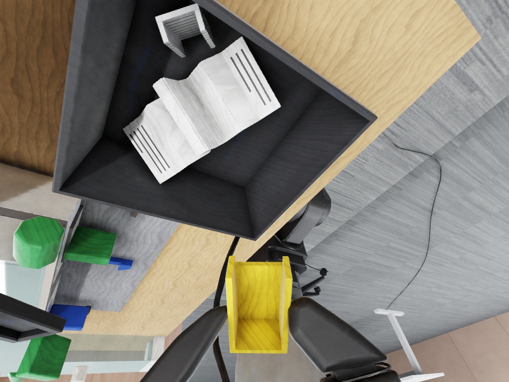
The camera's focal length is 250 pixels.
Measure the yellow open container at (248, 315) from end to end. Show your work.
Physical span ≈ 4.6 cm
Edge pixels: (258, 353), (259, 262)
Span in the image = sqrt((259 - 258)^2 + (353 - 262)^2) = 91 px
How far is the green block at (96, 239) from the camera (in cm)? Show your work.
Physical span ≈ 4.4 cm
Edge pixels: (68, 232), (114, 244)
Span in the image = sqrt((114 - 68)^2 + (244 - 232)^2) = 48 px
Depth = focal length * physical span / span in the image = 250 * 4.4 / 48 = 22.9 cm
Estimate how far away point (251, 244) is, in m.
0.337
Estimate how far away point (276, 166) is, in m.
0.212
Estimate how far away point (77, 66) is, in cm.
10.7
